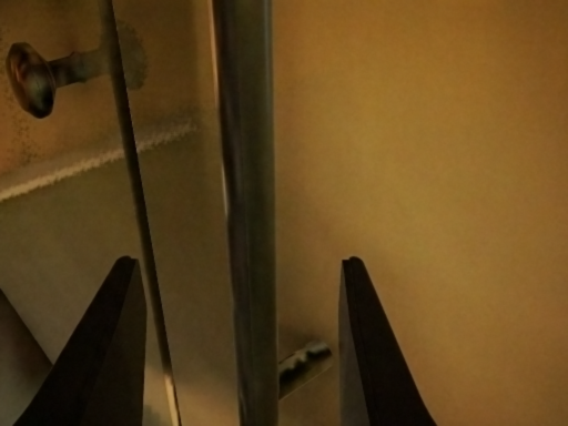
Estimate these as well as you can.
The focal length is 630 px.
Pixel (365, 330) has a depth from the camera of 8 centimeters.
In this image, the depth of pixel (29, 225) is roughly 47 centimeters.
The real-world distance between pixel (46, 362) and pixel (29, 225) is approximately 24 centimeters.
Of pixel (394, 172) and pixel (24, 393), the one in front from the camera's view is pixel (394, 172).
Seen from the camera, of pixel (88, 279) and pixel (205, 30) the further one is pixel (88, 279).
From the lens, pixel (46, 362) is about 65 centimeters away.
